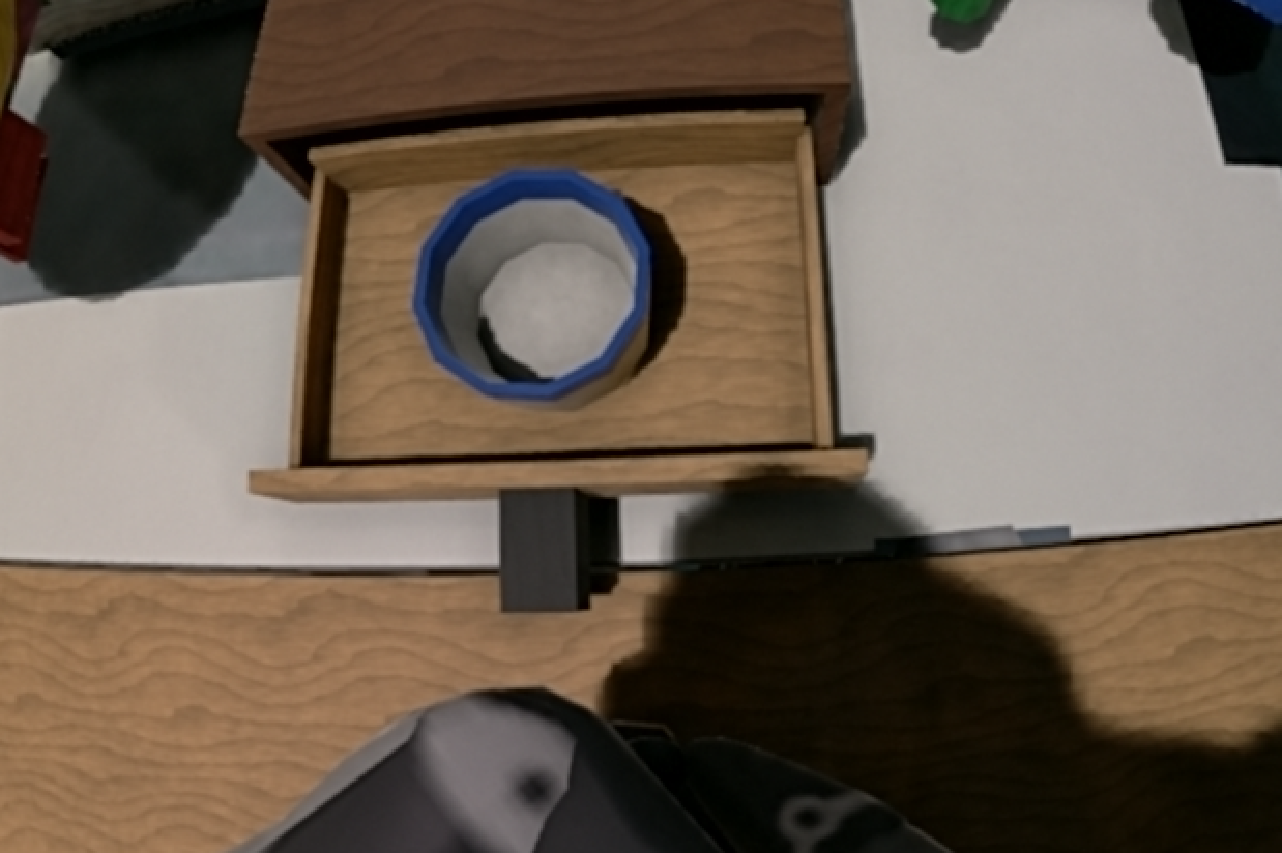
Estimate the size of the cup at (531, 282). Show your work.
Physical size ≈ 4.9 cm
Edge pixels: (531, 169), (531, 409)
Size in the image = 409 - 169 = 240 px
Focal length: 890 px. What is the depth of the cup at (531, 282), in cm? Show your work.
Distance from the camera = focal length · physical size / size in the image = 890 · 4.9 / 240 = 18.2 cm
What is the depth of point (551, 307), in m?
0.20
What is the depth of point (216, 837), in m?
0.18
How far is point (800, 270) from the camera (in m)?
0.20
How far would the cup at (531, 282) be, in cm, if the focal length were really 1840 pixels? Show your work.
Distance from the camera = focal length · physical size / size in the image = 1840 · 4.9 / 240 = 37.6 cm
